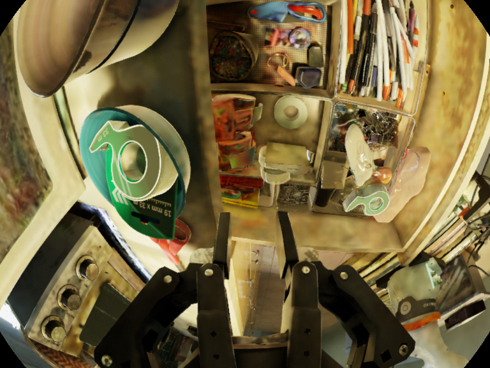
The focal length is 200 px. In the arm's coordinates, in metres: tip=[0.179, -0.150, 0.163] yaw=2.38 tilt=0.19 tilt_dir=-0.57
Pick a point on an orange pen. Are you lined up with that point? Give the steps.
Orange pen: pixel (350, 34)
Spot straight below the gripper: (275, 112)
Error right in the image ≈ 0.100 m
Error up in the image ≈ 0.144 m
Image right, in the arm's axes = (cos(yaw), sin(yaw)) = (cos(2.38), sin(2.38)) = (-0.724, 0.690)
Image up, in the arm's axes = (-sin(yaw), cos(yaw)) = (-0.690, -0.724)
Move = error right × image right + error up × image up = 0.100 × (-0.724, 0.690) + 0.144 × (-0.690, -0.724) = (-0.172, -0.035) m
Goal = tip + move = (0.179, -0.150) + (-0.172, -0.035) = (0.007, -0.185) m
Distance to move = √((-0.172)² + (-0.035)²) = 0.176 m
Lined up (within 0.02 m)? 0.176 ≥ 0.02, so no
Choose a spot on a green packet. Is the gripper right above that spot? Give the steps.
Green packet: pixel (141, 187)
Spot straight below the gripper: (275, 112)
Error right in the image ≈ -0.085 m
Error up in the image ≈ 0.012 m, after correcting for the viewing angle (in raw pixels, the point is below the landing spot)
Image right, in the arm's axes = (cos(yaw), sin(yaw)) = (cos(2.38), sin(2.38)) = (-0.724, 0.690)
Image up, in the arm's axes = (-sin(yaw), cos(yaw)) = (-0.690, -0.724)
Move = error right × image right + error up × image up = -0.085 × (-0.724, 0.690) + 0.012 × (-0.690, -0.724) = (0.053, -0.067) m
Goal = tip + move = (0.179, -0.150) + (0.053, -0.067) = (0.232, -0.217) m
Distance to move = √(0.053² + (-0.067)²) = 0.085 m
Lined up (within 0.02 m)? 0.085 ≥ 0.02, so no
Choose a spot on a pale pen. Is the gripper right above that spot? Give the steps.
Pale pen: pixel (383, 36)
Spot straight below the gripper: (275, 112)
Error right in the image ≈ 0.154 m
Error up in the image ≈ 0.157 m
Image right, in the arm's axes = (cos(yaw), sin(yaw)) = (cos(2.38), sin(2.38)) = (-0.724, 0.690)
Image up, in the arm's axes = (-sin(yaw), cos(yaw)) = (-0.690, -0.724)
Move = error right × image right + error up × image up = 0.154 × (-0.724, 0.690) + 0.157 × (-0.690, -0.724) = (-0.220, -0.007) m
Goal = tip + move = (0.179, -0.150) + (-0.220, -0.007) = (-0.041, -0.157) m
Distance to move = √((-0.220)² + (-0.007)²) = 0.220 m
Lined up (within 0.02 m)? 0.220 ≥ 0.02, so no
